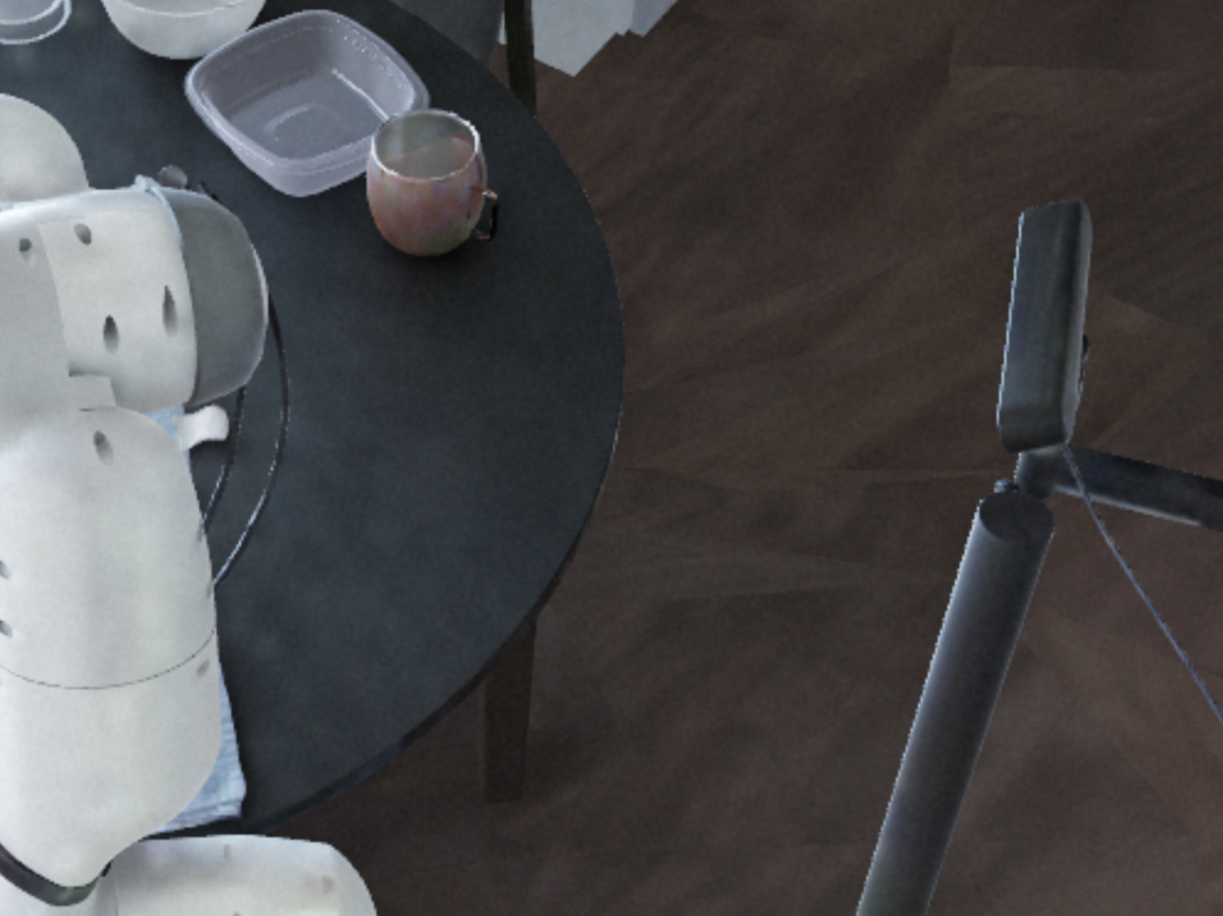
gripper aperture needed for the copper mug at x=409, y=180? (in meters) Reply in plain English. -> roughly 0.10 m
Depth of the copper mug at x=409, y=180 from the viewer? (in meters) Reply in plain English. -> It's about 2.18 m away.
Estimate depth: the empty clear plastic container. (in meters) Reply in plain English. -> That's 2.39 m.
